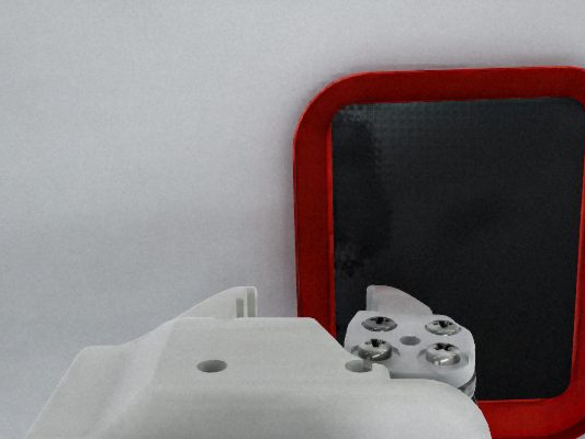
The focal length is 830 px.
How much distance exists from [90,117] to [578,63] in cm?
13.0

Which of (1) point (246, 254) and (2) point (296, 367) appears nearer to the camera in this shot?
(2) point (296, 367)

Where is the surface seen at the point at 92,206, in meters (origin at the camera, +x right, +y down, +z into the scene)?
(-0.055, -0.003, 0.229)

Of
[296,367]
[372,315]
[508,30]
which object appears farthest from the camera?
[508,30]

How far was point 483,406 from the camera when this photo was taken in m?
0.242

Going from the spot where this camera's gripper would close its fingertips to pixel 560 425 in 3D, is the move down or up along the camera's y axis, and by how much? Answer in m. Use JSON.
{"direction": "down", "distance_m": 0.040}

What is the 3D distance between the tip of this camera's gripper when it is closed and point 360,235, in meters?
0.027

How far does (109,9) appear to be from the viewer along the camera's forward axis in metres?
0.214

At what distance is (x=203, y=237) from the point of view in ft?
0.757

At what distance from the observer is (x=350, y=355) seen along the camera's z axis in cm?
11.9

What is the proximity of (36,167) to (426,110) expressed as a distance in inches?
4.18

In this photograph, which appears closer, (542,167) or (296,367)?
(296,367)

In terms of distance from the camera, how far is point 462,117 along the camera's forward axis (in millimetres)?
218

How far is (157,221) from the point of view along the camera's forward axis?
230 millimetres

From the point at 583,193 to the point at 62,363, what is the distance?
156 millimetres

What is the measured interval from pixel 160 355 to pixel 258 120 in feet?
0.367

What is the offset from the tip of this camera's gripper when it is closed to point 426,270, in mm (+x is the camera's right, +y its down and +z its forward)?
(33, -6, 19)

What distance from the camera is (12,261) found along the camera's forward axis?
0.233 metres

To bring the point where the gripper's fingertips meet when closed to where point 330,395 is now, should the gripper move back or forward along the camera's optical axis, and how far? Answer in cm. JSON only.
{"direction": "back", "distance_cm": 10.2}

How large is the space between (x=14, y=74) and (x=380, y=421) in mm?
154

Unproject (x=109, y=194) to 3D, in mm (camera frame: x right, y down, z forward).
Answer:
(-50, -7, 228)

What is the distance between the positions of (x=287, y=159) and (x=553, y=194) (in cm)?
7.3

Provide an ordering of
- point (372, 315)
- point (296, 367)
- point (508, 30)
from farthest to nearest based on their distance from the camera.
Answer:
point (508, 30), point (372, 315), point (296, 367)

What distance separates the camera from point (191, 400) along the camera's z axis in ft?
0.357

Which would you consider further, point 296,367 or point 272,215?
point 272,215

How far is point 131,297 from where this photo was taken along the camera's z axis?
236mm

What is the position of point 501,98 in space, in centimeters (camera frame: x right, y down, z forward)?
(5.5, -3.2, 21.7)
